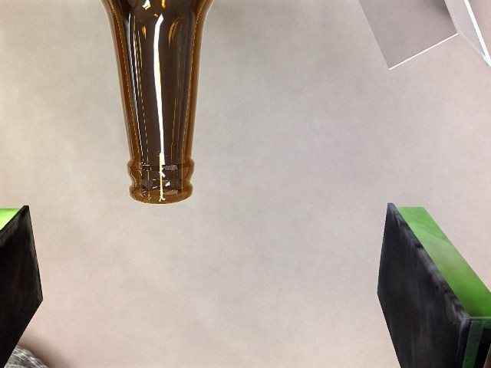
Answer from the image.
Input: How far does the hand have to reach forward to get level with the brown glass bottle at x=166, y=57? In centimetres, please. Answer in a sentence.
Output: The approach depth from the fingertips to the brown glass bottle at x=166, y=57 is about 7.5 centimetres.
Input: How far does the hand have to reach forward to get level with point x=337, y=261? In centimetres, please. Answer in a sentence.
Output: The approach depth from the fingertips to point x=337, y=261 is about 10.4 centimetres.
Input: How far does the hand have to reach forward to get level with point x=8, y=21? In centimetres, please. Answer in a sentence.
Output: The approach depth from the fingertips to point x=8, y=21 is about 11.9 centimetres.
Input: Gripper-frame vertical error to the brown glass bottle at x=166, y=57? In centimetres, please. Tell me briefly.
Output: Move 2.8 centimetres up.
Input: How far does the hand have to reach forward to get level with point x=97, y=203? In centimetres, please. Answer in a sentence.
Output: The approach depth from the fingertips to point x=97, y=203 is about 10.8 centimetres.
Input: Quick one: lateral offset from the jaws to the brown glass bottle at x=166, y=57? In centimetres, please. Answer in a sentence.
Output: Taken left-right from the claw, the brown glass bottle at x=166, y=57 is located 1.9 centimetres to the left.
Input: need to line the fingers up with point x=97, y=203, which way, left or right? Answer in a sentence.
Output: Horizontally, point x=97, y=203 is offset from the gripper to the left.
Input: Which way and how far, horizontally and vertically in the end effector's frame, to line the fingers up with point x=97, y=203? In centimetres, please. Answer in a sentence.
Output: The gripper should go 6.2 centimetres to the left and 4.5 centimetres down.
